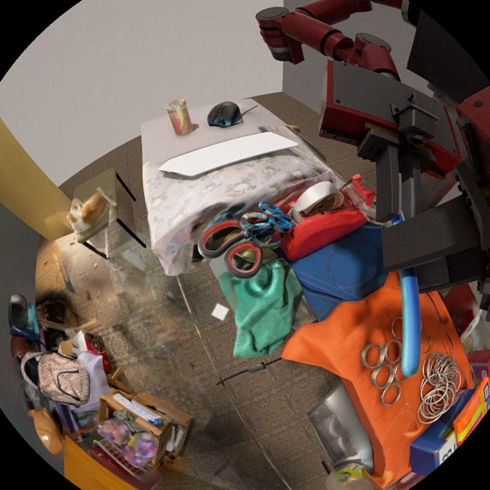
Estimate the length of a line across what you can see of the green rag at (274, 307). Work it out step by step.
Physical size ≈ 9.2 cm
Edges: (235, 309), (296, 307)
Apparent size = √((296 - 235)² + (309 - 307)²) = 61 px
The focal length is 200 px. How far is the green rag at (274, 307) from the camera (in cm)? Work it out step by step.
Distance = focal length · physical size / apparent size = 200 · 9.2 / 61 = 30.2 cm
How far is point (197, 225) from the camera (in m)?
0.31
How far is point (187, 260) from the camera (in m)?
0.33
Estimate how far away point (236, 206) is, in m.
0.29
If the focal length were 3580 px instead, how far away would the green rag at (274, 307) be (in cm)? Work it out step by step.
Distance = focal length · physical size / apparent size = 3580 · 9.2 / 61 = 539.9 cm
